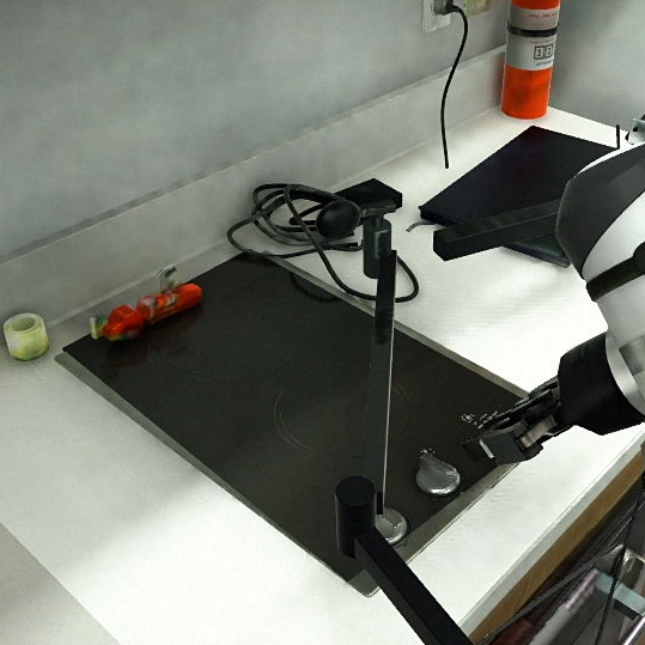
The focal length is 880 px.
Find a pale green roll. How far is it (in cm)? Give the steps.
Position in the image: (22, 339)
Opposite edges: (20, 314), (32, 359)
Span in pixels = sqrt((32 - 20)^2 + (359 - 314)^2) = 47 px
Actual span ≈ 5.3 cm
Depth = focal length * actual span / span in pixels = 880 * 5.3 / 47 = 99.2 cm
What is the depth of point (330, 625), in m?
0.720
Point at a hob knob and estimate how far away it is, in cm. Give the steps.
Position in the image: (429, 473)
Opposite edges: (419, 469), (455, 488)
Span in pixels = sqrt((455 - 419)^2 + (488 - 469)^2) = 41 px
Actual span ≈ 3.9 cm
Depth = focal length * actual span / span in pixels = 880 * 3.9 / 41 = 83.7 cm
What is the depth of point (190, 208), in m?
1.144
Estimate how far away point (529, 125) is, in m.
1.541
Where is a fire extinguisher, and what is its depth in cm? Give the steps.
Position in the image: (525, 70)
Opposite edges: (507, 34), (556, 39)
Span in pixels = sqrt((556 - 507)^2 + (39 - 34)^2) = 49 px
Actual span ≈ 8.2 cm
Depth = focal length * actual span / span in pixels = 880 * 8.2 / 49 = 147.3 cm
